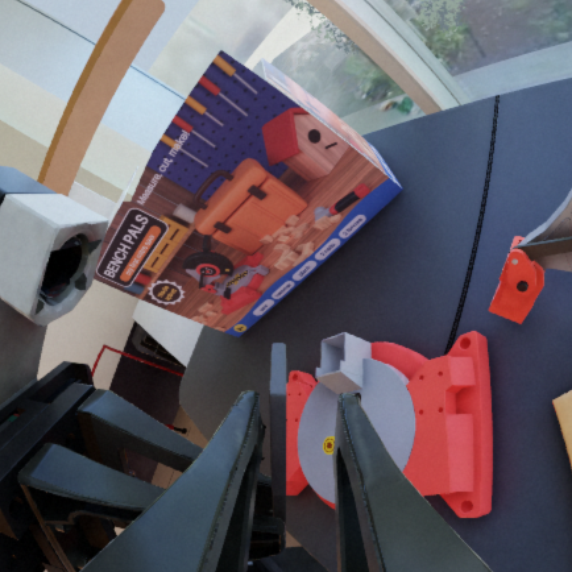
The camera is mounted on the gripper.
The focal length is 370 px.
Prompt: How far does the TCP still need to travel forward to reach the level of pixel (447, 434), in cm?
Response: 9.0 cm

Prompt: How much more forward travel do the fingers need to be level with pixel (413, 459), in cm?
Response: 8.6 cm

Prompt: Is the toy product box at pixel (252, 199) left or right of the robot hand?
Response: Left

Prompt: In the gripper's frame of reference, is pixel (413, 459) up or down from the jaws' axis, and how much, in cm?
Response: Down by 19.2 cm

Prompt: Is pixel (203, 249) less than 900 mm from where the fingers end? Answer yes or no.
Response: Yes

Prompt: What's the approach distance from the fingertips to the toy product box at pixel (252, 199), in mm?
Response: 378 mm

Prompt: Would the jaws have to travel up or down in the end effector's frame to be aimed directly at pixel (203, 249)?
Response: Down

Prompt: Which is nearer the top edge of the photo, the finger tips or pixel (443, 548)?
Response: The finger tips

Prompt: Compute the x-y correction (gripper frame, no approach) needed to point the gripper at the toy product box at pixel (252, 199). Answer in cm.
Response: Left by 6.9 cm, down by 8.2 cm

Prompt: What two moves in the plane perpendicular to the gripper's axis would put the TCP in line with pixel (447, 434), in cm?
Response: Right by 11.6 cm, down by 16.3 cm

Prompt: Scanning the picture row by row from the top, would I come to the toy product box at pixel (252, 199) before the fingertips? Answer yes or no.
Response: Yes

